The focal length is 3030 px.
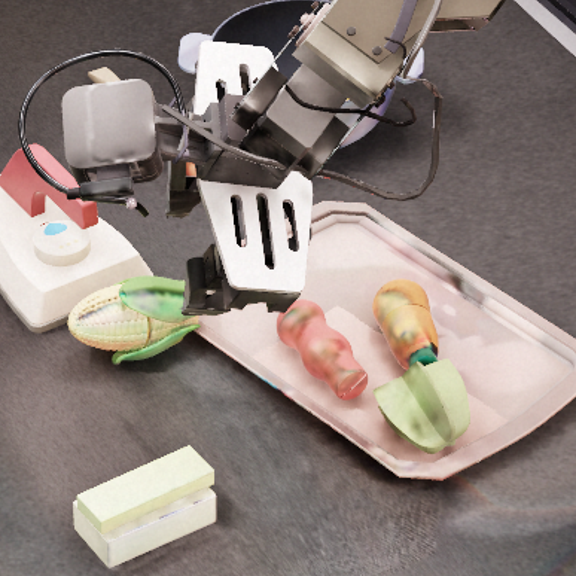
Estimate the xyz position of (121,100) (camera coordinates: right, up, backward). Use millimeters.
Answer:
(-85, 96, -1551)

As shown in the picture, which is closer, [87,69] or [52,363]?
[52,363]

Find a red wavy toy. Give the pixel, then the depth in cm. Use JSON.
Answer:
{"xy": [319, 349], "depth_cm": 171.3}

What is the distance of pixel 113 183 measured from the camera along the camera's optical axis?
60.51 inches

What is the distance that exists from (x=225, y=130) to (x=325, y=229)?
290mm

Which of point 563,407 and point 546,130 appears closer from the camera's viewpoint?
point 563,407

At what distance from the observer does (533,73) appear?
77.70 inches

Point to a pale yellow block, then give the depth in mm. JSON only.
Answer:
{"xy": [133, 500], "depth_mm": 1606}

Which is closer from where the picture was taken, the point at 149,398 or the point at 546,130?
the point at 149,398

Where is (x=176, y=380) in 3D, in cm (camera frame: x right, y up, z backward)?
(-6.4, -5.3, -173.3)

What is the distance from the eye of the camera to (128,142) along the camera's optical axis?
60.68 inches

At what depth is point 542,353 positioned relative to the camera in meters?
1.750

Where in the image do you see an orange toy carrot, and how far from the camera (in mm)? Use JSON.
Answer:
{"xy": [413, 344], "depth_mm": 1718}

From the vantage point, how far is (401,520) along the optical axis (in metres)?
1.646

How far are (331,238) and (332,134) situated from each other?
29.3 cm

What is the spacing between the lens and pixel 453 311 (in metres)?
1.778

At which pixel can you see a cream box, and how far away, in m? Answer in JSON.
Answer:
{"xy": [143, 535], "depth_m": 1.612}

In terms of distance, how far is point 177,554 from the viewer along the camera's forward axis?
1.622 m

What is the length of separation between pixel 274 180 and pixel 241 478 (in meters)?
0.179

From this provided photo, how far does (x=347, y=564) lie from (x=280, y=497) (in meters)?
0.063

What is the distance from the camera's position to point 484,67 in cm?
197.8
